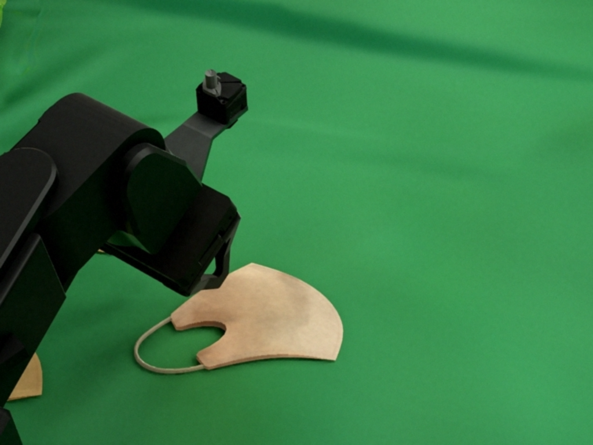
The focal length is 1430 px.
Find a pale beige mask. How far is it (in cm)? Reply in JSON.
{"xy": [285, 328], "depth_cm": 103.0}
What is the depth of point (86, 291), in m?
1.054
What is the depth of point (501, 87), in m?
1.329
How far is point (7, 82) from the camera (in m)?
1.266
